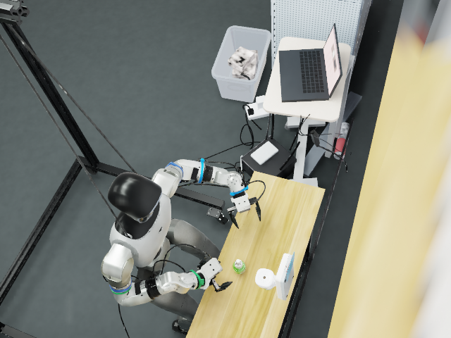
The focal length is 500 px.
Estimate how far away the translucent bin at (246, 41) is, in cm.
298.7
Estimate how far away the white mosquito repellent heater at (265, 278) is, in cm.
147.5
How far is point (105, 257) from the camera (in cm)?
144.7
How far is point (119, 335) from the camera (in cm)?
240.7
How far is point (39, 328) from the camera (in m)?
2.46
